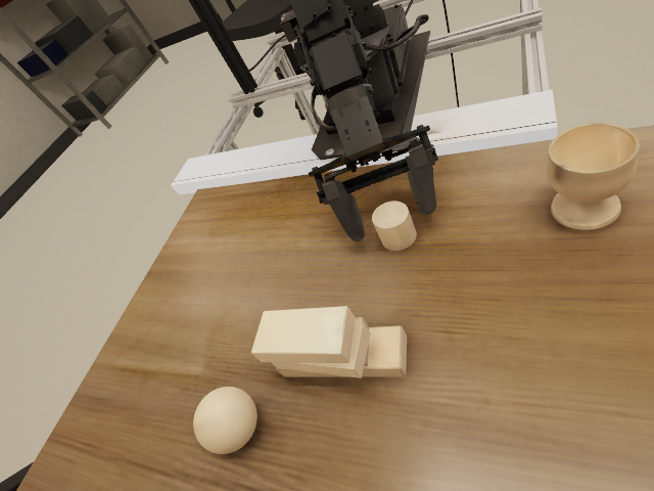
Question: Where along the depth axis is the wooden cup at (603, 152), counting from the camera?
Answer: 0.255m

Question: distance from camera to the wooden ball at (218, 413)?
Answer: 0.244m

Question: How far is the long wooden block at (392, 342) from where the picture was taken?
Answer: 0.255m

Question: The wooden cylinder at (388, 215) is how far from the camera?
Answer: 0.306m

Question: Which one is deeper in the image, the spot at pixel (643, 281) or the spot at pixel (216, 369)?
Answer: the spot at pixel (216, 369)

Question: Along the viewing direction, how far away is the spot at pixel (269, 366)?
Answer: 0.299m

